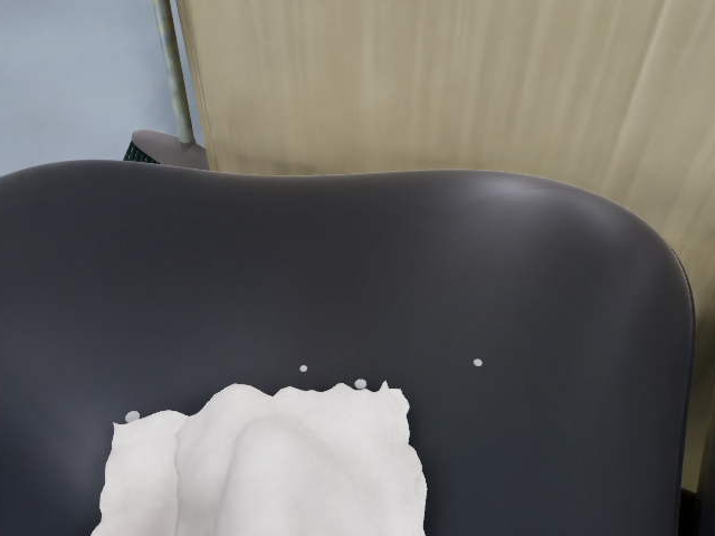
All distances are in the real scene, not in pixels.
I'm wondering how far pixel column 57, row 495 is from pixel column 388, row 207. Roughly is fine. Use a full sentence. Answer: The estimated distance from pixel column 57, row 495 to pixel column 388, row 207 is 16 centimeters.
If you measured from the camera, would pixel column 161, row 134 or pixel column 518, row 120 be closer? Use a full sentence. Answer: Of pixel column 161, row 134 and pixel column 518, row 120, the camera is closer to pixel column 518, row 120.
Measure pixel column 161, row 134 to pixel column 291, row 25, straight line. Roughly is fine. Use a full sentence. Answer: The direct distance between pixel column 161, row 134 and pixel column 291, row 25 works out to 45 centimeters.
Is pixel column 291, row 25 at less than 74 centimeters from the camera? Answer: yes
distance camera pixel column 57, row 495
Roughly is fine. Use a full sentence. Answer: Along the camera's viewing axis, pixel column 57, row 495 is 18 centimeters out.
camera to pixel column 388, row 207 longer than camera to pixel column 534, row 462? Answer: yes
